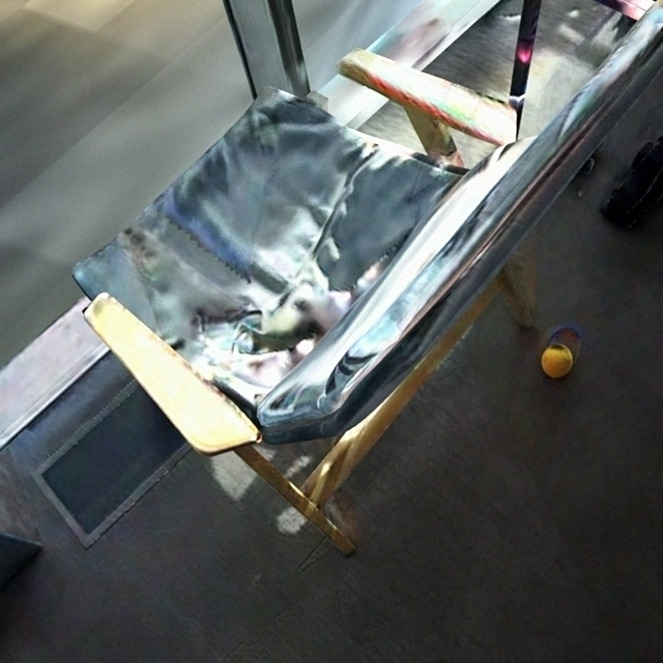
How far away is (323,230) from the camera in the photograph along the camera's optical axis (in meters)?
1.272

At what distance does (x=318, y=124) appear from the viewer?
1.380 meters

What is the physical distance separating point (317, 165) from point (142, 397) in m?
0.722

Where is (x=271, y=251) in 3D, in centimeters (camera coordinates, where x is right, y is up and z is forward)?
(-11.4, 15.2, 126.1)

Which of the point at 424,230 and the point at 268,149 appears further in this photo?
the point at 268,149

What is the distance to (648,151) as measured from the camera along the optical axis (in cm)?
156.9

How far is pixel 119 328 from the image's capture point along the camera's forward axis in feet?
3.441

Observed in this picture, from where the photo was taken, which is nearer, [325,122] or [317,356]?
[317,356]

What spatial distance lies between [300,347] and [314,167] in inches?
14.84

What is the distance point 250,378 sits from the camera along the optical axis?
1.157m

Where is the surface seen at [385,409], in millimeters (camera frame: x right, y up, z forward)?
(110, -159, 1348)

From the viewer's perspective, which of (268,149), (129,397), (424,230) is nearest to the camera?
(424,230)

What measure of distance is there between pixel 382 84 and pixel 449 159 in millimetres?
190

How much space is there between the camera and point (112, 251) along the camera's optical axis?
4.303ft

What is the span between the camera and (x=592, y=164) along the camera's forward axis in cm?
170.4

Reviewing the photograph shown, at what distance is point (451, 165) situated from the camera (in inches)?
48.84

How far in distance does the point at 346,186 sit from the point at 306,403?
0.610 meters
